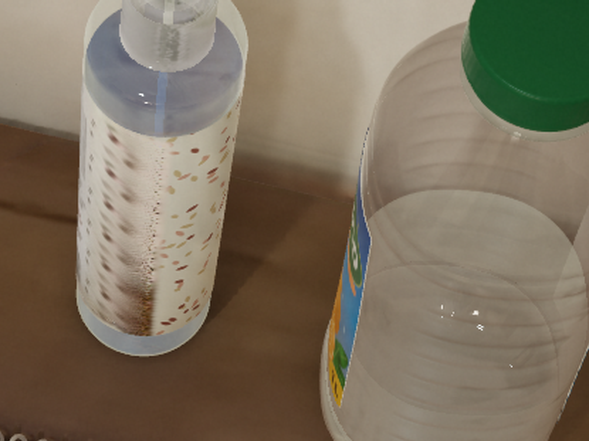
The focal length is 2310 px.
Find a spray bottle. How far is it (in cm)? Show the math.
Position in the image: (169, 122)
Edge pixels: (79, 173), (229, 180)
Span in pixels = sqrt((229 - 79)^2 + (180 - 173)^2) = 150 px
Physical span: about 4.6 cm
Depth = focal length * physical span / span in pixels = 2310 * 4.6 / 150 = 70.8 cm
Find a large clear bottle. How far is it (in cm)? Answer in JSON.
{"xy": [436, 230], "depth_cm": 61.6}
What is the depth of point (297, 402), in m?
0.791
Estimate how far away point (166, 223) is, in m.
0.704
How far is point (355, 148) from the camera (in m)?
0.823
